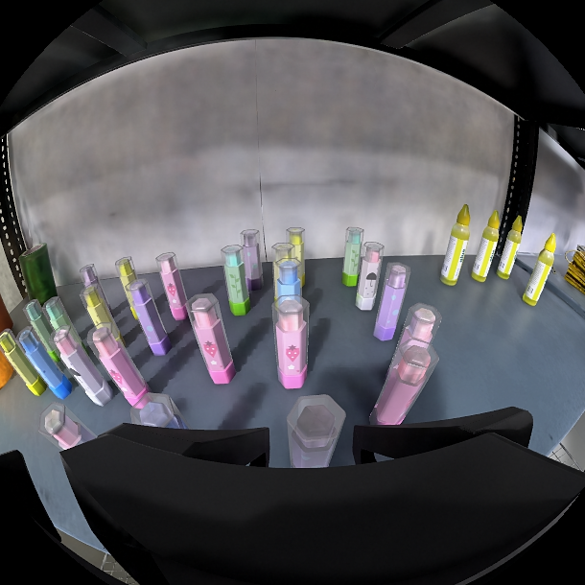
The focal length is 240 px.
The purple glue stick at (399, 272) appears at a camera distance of 0.183 m.
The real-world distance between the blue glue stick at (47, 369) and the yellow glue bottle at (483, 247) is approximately 0.567 m.
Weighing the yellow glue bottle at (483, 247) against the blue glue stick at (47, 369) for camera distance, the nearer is the blue glue stick.
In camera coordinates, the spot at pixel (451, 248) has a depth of 0.287 m.
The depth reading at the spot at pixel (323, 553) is 0.013 m.
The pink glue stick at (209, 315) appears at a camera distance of 0.146 m.
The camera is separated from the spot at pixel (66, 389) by 0.144 m.
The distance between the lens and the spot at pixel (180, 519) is 0.016 m.
